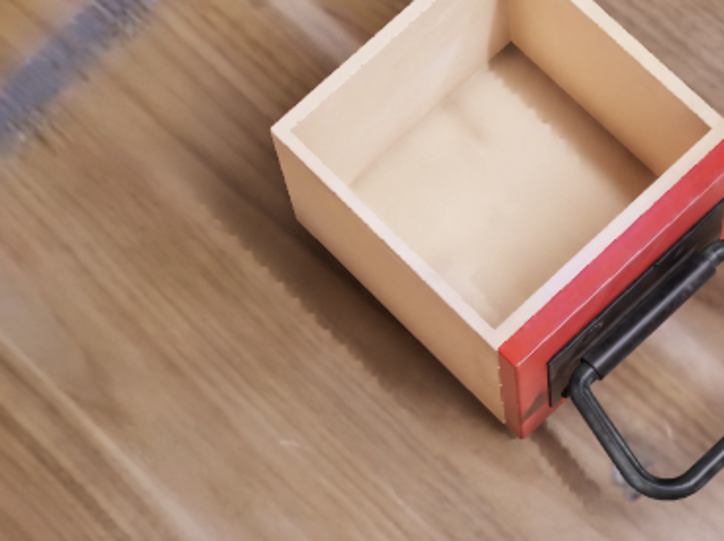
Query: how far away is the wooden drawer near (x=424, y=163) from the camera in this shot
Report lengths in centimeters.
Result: 99.4 cm.
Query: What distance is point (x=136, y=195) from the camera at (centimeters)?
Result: 100.1 cm.
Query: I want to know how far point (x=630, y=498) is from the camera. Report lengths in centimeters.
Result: 94.7 cm.
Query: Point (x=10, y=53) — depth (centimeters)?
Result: 102.5 cm.
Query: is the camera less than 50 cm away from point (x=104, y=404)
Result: No.
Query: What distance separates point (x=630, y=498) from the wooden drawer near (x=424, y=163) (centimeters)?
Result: 14.9 cm.
